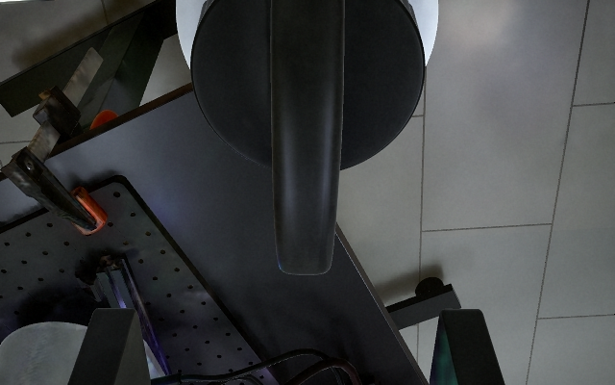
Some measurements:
**I need to know which of pixel (x=273, y=22) and pixel (x=171, y=148) is farther from the camera.**
pixel (x=171, y=148)

**Give the 3D distance separating pixel (x=548, y=279) and pixel (x=171, y=148). I need it in metres. Just the number.**
1.31

**Tell me the distance from the viewpoint to pixel (x=169, y=224). I need it in metres. Just the number.**
0.68

**I want to know how far pixel (x=511, y=285) is from pixel (x=169, y=224). I need it in metres. Just the number.**
1.23

**Is pixel (x=511, y=285) set back farther from the camera than pixel (x=15, y=105)?**
yes

